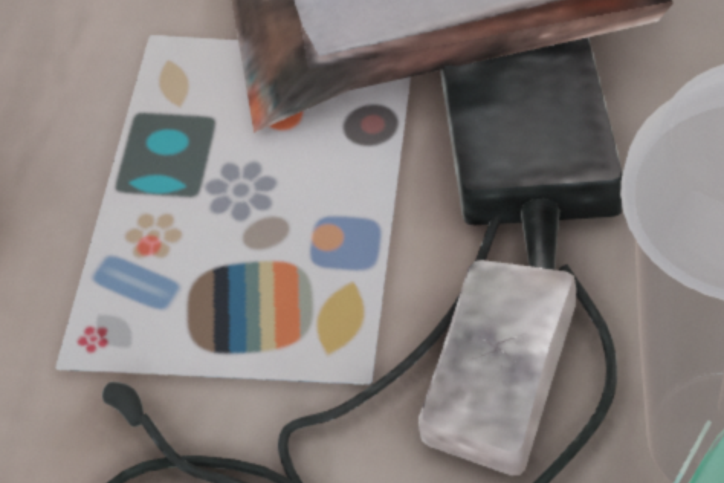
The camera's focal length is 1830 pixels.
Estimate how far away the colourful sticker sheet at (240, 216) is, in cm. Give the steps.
Physical size: about 14.3 cm
Opposite edges: (102, 199), (390, 235)
Size in pixels = sqrt((390 - 102)^2 + (235 - 199)^2) = 290 px
Distance from the camera = focal length * physical size / size in pixels = 1830 * 14.3 / 290 = 90.2 cm
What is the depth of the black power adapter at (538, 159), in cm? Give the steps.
Physical size: about 7.4 cm
Opposite edges: (456, 176), (615, 144)
Size in pixels = sqrt((615 - 456)^2 + (176 - 144)^2) = 162 px
Distance from the camera = focal length * physical size / size in pixels = 1830 * 7.4 / 162 = 83.6 cm
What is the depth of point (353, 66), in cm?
88.5
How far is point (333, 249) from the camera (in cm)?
85.1
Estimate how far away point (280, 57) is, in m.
0.909
